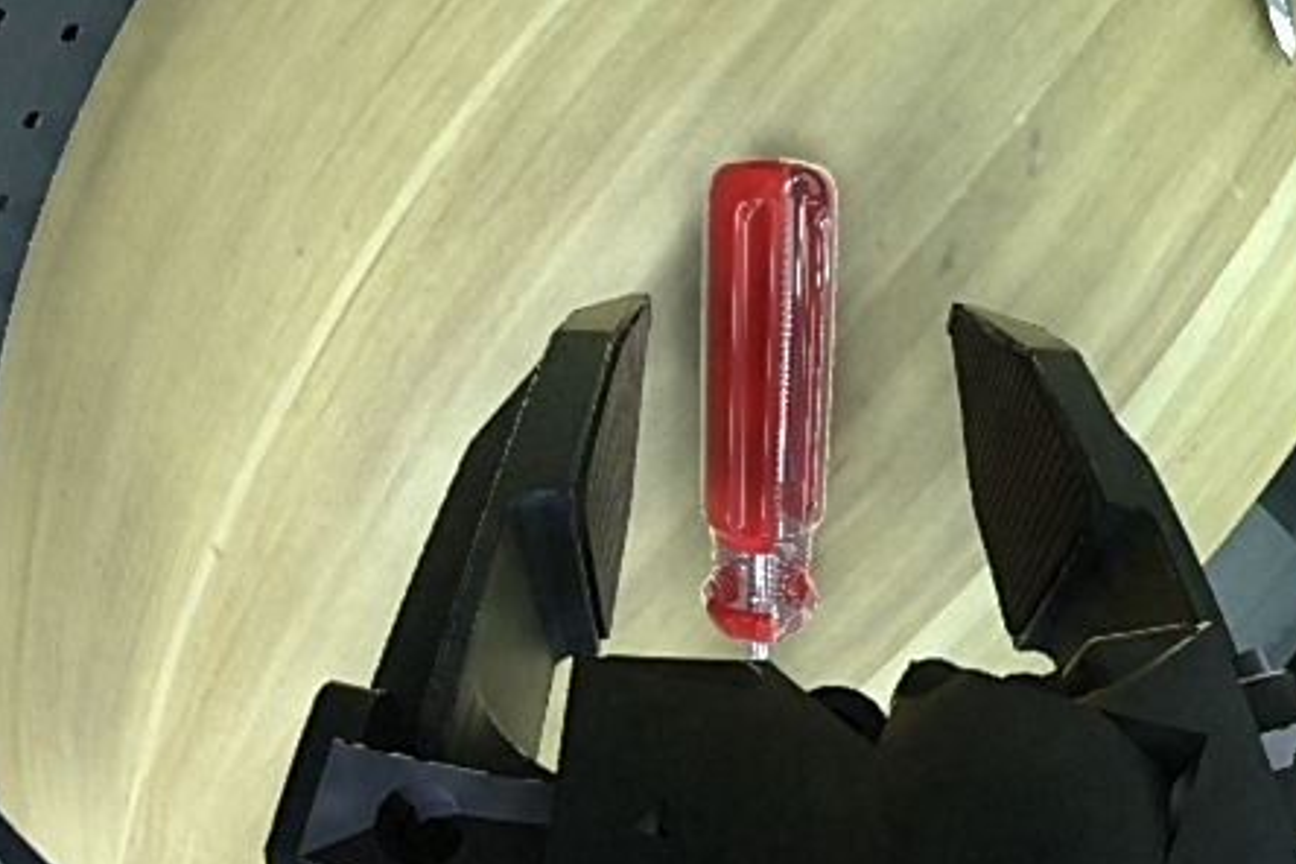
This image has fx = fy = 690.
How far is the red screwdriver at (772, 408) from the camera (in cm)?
11.4
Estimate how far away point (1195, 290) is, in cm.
12.8
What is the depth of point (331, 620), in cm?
14.1
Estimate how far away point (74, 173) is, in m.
0.12
